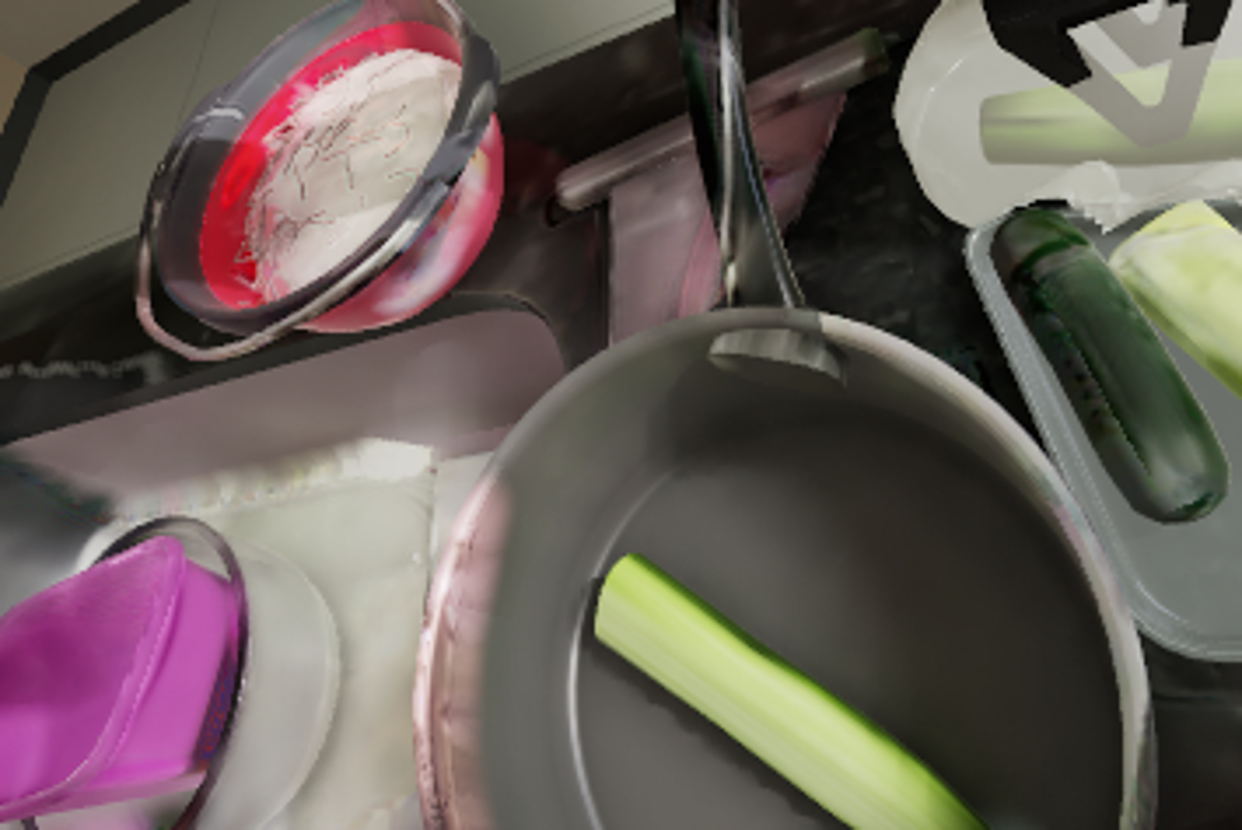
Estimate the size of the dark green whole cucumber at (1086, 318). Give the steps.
Physical size: about 11.7 cm
Edge pixels: (1025, 210), (1198, 517)
Size in pixels = sqrt((1198 - 1025)^2 + (517 - 210)^2) = 352 px
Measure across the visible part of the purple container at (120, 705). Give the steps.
Physical size: about 13.9 cm
Edge pixels: (37, 592), (84, 808)
Size in pixels = sqrt((84 - 37)^2 + (808 - 592)^2) = 221 px
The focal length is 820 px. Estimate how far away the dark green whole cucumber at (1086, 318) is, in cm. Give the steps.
Depth = focal length * physical size / size in pixels = 820 * 11.7 / 352 = 27.3 cm
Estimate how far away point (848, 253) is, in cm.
36.3
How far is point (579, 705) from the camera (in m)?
0.331
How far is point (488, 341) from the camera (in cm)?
52.4
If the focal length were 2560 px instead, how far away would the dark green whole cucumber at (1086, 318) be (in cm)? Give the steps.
Depth = focal length * physical size / size in pixels = 2560 * 11.7 / 352 = 85.1 cm
